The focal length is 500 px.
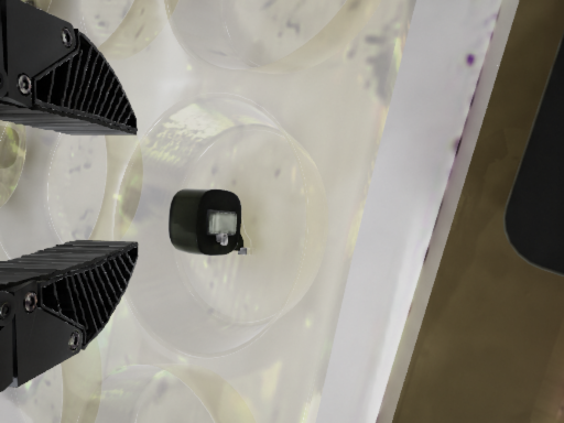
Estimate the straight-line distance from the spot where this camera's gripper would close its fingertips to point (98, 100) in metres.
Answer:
0.043

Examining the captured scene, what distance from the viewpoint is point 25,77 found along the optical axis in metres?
0.123

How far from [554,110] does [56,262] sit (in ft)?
2.266

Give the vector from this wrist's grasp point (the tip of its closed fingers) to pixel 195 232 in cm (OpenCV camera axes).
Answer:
(3.0, 1.8, 1.9)

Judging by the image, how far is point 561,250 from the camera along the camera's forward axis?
2.160ft

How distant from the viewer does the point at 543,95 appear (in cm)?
68.8

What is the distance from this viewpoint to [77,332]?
148 millimetres

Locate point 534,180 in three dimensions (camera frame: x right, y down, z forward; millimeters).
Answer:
(341, -42, 679)

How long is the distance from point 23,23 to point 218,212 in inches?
4.40

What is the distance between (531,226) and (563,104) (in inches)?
6.55

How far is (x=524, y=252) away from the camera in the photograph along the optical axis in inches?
26.98

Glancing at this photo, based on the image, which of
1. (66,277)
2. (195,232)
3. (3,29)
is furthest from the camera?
(195,232)

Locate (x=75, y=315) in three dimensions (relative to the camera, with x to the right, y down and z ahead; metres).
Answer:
(-0.060, 0.030, 0.146)

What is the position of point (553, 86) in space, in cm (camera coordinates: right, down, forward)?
(36.4, -16.8, 67.5)

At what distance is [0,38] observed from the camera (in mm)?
115

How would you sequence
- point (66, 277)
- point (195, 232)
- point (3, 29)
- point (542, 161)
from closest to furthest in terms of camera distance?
point (3, 29)
point (66, 277)
point (195, 232)
point (542, 161)

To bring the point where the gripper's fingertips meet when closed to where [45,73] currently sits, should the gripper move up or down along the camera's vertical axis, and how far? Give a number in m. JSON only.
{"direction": "up", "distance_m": 0.027}

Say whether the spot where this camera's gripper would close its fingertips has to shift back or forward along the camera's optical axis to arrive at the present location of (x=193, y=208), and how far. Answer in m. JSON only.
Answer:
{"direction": "forward", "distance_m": 0.021}

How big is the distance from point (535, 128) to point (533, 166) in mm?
54

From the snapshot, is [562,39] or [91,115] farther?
[562,39]

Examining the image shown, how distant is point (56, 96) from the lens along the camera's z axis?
13.9 cm

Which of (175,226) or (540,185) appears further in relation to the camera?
(540,185)

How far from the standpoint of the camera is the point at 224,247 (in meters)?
0.223

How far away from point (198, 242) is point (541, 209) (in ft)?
1.970

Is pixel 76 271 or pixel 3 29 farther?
pixel 76 271

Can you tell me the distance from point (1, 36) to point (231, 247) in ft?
0.434

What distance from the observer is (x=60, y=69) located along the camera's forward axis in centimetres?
14.1
